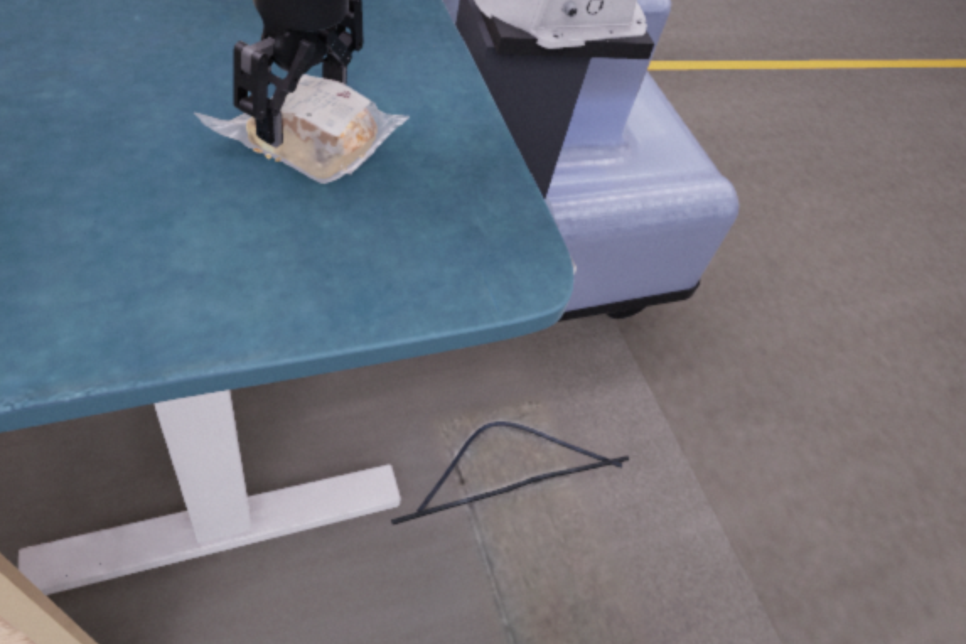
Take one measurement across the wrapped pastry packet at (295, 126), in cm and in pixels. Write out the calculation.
Actual size ≈ 8.7 cm
Endpoints: (278, 161), (320, 77)
Size in pixels = sqrt((320 - 278)^2 + (161 - 77)^2) = 94 px
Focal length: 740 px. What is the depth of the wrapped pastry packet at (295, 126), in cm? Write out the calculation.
Depth = focal length * actual size / size in pixels = 740 * 8.7 / 94 = 68.5 cm
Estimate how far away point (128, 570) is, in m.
1.12
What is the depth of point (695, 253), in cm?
144.1
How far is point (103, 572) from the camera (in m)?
1.10
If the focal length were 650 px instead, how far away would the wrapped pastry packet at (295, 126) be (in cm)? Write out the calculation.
Depth = focal length * actual size / size in pixels = 650 * 8.7 / 94 = 60.2 cm
